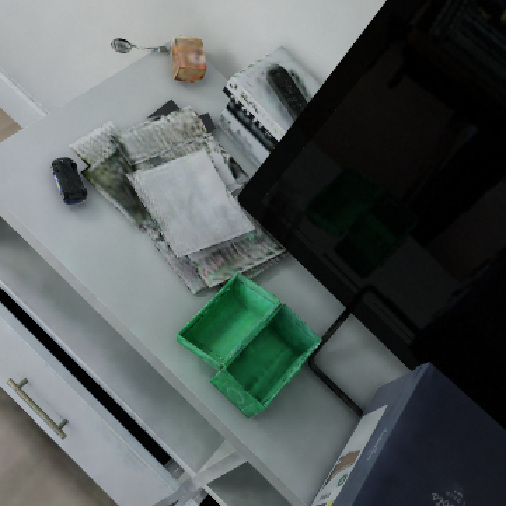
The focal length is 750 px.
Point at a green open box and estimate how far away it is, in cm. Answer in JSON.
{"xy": [230, 321], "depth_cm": 106.2}
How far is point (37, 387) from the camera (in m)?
1.261
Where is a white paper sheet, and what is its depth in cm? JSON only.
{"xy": [191, 216], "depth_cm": 110.2}
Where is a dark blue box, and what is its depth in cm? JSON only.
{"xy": [338, 480], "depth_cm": 97.3}
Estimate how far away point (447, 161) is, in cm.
87.4
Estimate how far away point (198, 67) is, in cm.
121.5
